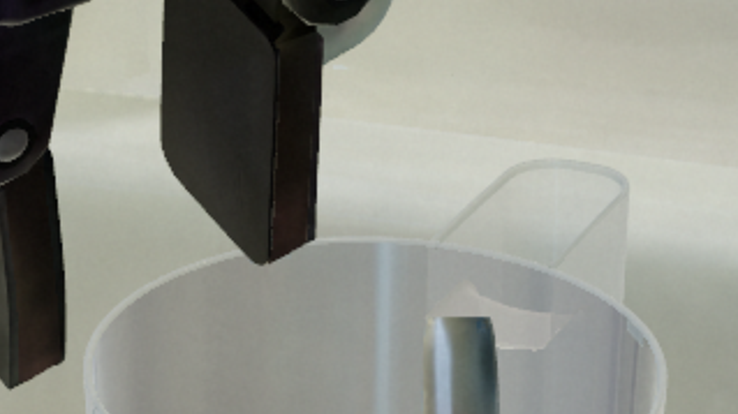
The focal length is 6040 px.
How far away does the silver spoon @ <452, 410> sit from the point where this was shot?
Answer: around 1338 mm
How far does the surface at <429, 396> sit from the silver spoon @ <452, 410>?
Answer: around 6 mm
The surface at <239, 1> — depth?
Answer: around 665 mm
Distance from camera: which is greater, the surface at <429, 396> or the surface at <5, 244>?
Answer: the surface at <429, 396>
